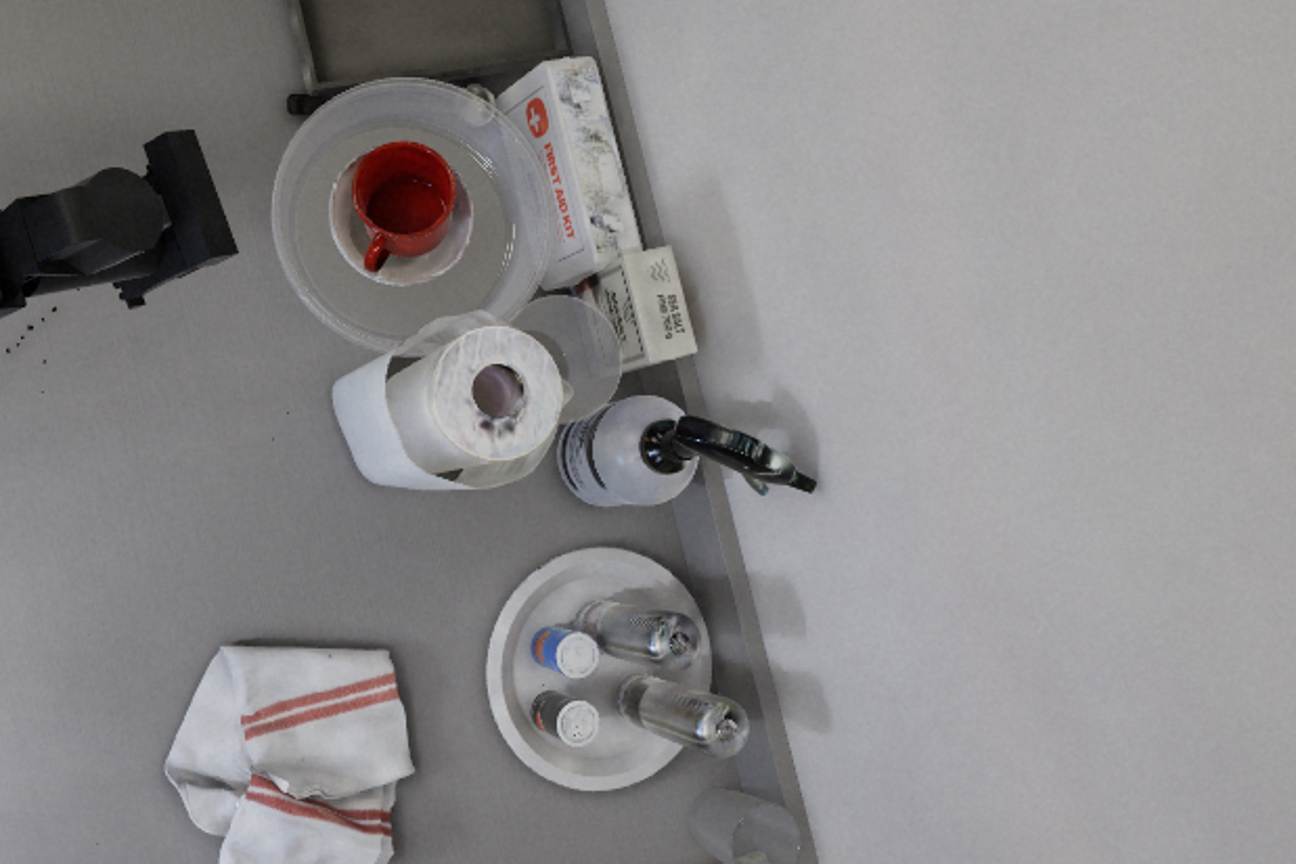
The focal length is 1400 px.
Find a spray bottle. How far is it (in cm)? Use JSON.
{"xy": [652, 429], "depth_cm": 122.8}
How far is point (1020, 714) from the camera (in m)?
0.952
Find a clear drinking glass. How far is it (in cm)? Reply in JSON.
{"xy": [756, 823], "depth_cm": 136.7}
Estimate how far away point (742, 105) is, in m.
1.140
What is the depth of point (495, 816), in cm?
131.9
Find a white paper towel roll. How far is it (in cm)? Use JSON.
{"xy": [451, 417], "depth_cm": 107.0}
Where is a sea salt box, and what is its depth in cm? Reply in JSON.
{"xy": [631, 285], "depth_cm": 125.0}
